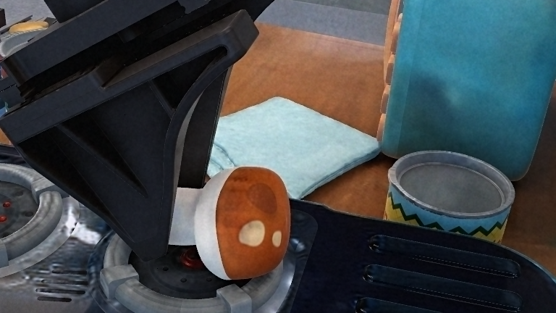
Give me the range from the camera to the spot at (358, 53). 0.709 meters
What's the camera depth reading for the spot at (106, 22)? 0.244 meters
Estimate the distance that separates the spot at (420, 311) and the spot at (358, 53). 0.434 meters
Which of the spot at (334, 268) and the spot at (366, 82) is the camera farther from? The spot at (366, 82)
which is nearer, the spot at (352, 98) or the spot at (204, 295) The spot at (204, 295)
